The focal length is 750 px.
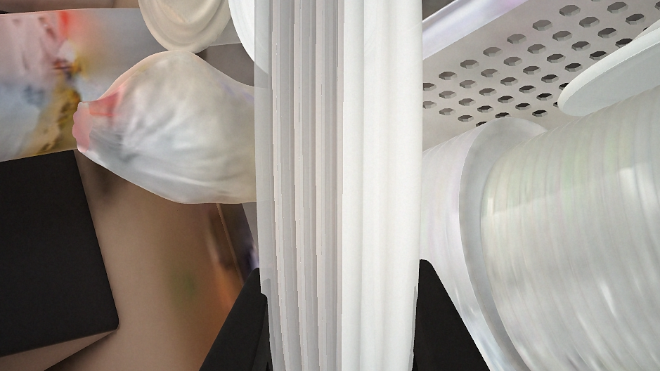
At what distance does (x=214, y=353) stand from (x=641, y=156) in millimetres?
192

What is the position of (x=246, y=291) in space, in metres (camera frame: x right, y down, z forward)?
(-0.013, 0.016, 0.117)

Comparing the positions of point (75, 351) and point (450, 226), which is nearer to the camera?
point (450, 226)

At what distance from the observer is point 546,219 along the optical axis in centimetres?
27.0

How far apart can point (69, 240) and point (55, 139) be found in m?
0.172

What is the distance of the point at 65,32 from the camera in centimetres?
51.7

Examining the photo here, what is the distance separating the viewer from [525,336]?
0.913ft

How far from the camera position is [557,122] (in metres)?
0.377

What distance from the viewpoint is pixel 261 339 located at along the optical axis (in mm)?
107

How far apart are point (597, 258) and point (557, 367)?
0.050 m

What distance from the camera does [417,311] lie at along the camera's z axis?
10.9 cm

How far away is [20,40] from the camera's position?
0.497 meters

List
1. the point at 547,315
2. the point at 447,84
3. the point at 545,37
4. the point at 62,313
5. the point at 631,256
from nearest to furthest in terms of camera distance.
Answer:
the point at 631,256 → the point at 547,315 → the point at 545,37 → the point at 447,84 → the point at 62,313

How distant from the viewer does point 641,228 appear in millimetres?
243

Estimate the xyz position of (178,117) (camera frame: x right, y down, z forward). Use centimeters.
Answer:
(-8.5, -3.8, 42.2)

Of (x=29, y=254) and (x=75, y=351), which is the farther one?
(x=75, y=351)

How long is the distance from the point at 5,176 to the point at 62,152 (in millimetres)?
61

